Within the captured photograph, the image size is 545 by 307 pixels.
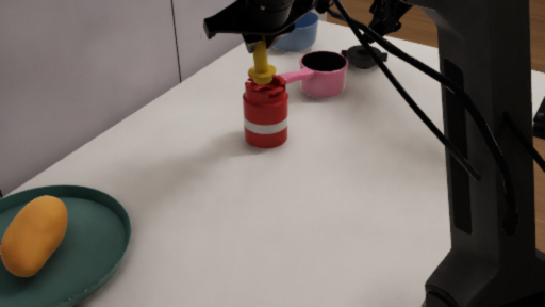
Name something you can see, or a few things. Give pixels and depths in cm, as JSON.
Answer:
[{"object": "can", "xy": [268, 109], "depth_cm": 87.1}, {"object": "orange yellow mango", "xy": [42, 239], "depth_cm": 68.4}, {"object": "pink saucepan", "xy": [327, 65], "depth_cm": 109.1}, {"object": "yellow flanged tube", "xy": [264, 71], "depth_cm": 84.4}]

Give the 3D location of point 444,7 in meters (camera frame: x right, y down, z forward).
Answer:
(0.104, -0.088, 0.353)

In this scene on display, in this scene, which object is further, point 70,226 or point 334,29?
point 334,29

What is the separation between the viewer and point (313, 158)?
89.8 centimetres

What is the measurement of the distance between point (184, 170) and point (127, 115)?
20.3cm

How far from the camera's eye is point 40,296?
26.47 inches

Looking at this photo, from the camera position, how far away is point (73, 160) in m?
0.894

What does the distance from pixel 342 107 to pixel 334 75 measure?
2.25 inches

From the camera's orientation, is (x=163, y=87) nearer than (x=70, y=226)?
No

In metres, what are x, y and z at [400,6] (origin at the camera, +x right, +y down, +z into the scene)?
(0.220, -0.251, 1.002)

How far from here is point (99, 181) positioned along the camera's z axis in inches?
33.52

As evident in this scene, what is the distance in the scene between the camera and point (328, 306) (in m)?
0.664

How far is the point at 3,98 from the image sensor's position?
0.786m

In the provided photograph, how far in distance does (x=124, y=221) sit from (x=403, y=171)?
1.343 feet

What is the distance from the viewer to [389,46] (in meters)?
0.340

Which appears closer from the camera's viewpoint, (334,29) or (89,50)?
(89,50)

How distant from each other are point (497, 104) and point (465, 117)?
2.2cm

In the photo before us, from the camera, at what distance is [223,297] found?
2.212 ft
